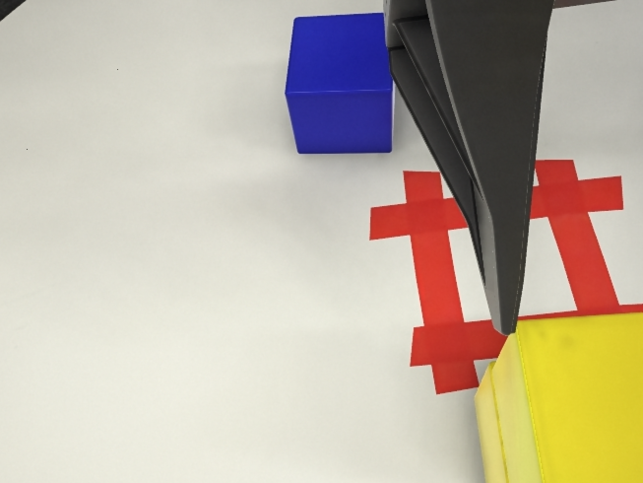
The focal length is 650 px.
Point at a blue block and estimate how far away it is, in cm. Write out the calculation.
Position in the image: (345, 82)
Edge pixels: (339, 15), (339, 153)
Apparent span = 153 - 15 = 138 px
Physical span ≈ 6.7 cm
Distance from the camera = focal length * physical span / apparent span = 650 * 6.7 / 138 = 31.6 cm
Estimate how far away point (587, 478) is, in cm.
16.8
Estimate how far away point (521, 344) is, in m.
0.186
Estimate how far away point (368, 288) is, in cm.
30.9
